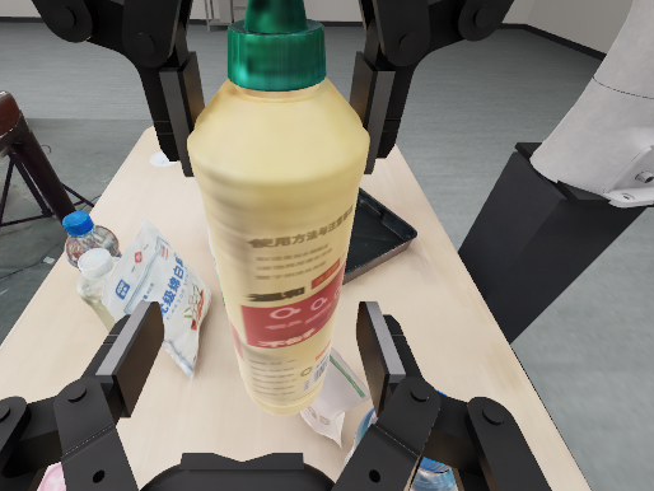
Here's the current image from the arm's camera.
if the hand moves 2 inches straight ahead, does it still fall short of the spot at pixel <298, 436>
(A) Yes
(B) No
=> (A) Yes
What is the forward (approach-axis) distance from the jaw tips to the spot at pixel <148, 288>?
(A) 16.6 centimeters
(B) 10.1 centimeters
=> (A) 16.6 centimeters
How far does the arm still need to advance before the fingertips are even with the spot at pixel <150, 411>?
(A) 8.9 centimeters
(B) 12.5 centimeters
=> (B) 12.5 centimeters
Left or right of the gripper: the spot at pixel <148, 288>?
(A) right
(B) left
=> (B) left
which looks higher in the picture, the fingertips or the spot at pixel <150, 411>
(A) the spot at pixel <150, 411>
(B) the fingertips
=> (B) the fingertips
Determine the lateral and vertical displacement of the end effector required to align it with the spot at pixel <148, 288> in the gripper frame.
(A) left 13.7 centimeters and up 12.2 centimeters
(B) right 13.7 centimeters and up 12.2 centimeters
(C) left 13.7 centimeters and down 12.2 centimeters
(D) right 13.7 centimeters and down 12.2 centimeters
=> (C) left 13.7 centimeters and down 12.2 centimeters
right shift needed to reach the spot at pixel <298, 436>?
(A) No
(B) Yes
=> (B) Yes
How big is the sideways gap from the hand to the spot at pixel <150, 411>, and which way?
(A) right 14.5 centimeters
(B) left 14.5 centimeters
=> (B) left 14.5 centimeters
